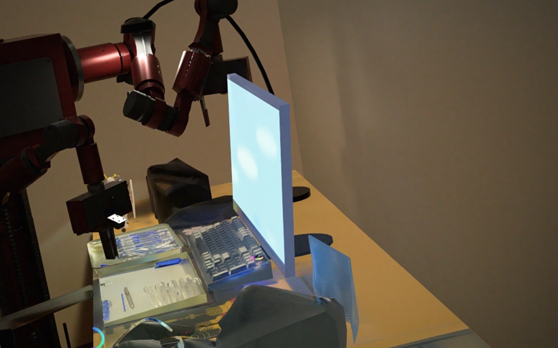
the depth at the black angular block @ (176,178) (meters)? A rough figure will do.
I'd estimate 2.5m.
the depth at the monitor @ (259,140) (meters)? A rough figure will do.
I'd estimate 2.0m.
the depth at the thin blue panel @ (331,270) (meters)? A rough figure will do.
I'd estimate 1.7m.
the depth at the surface at (217,226) (meters)? A rough figure will do.
I'd estimate 2.3m.
the depth at the surface at (46,84) (meters)? A rough figure will do.
I'd estimate 2.3m.
the depth at the surface at (53,346) (meters)? A rough figure will do.
I'd estimate 2.7m.
Tell me the distance from the viewpoint to the surface at (233,202). Measure in meters. A rough figure will do.
Approximately 2.4m.
Next: the surface at (232,202) or the surface at (125,326), which is closer to the camera?
The surface at (125,326).
